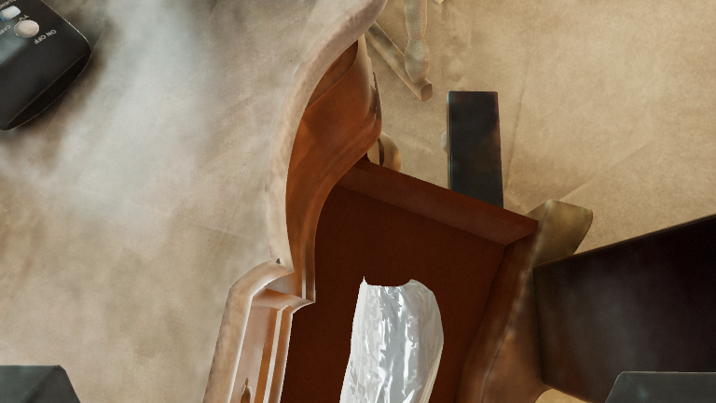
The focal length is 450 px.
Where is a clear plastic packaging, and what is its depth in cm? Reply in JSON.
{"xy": [409, 352], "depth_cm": 29.9}
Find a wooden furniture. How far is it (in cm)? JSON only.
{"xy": [411, 63], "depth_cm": 66.1}
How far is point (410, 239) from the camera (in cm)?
38.7
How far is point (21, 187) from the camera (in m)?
0.171
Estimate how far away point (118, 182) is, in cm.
17.0
